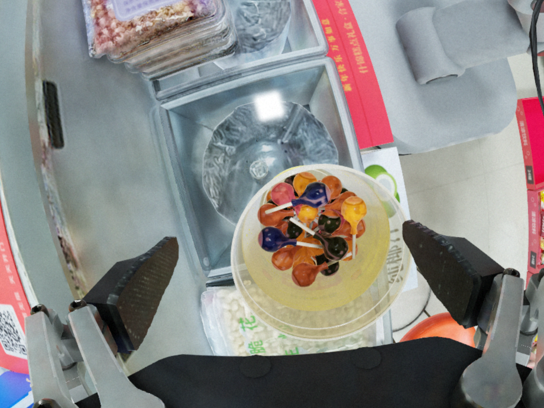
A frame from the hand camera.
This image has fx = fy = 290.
<question>Does the camera see the stacked food container at (198,48) from a shorter distance than the blue lollipop at (269,236)?</question>
<answer>no</answer>
<question>Could you figure out which of the orange-red lollipop at (306,277) and the spot at (54,207) is farther away?</question>
<answer>the orange-red lollipop at (306,277)</answer>
<question>From the camera, how far is the dark lollipop at (334,245)?</question>
<answer>273 millimetres</answer>
<question>Let me know the depth of the stacked food containers at (151,47).</question>
<answer>275 millimetres</answer>
<question>What is the depth value of the spot at (44,152)?</question>
<answer>178 millimetres</answer>
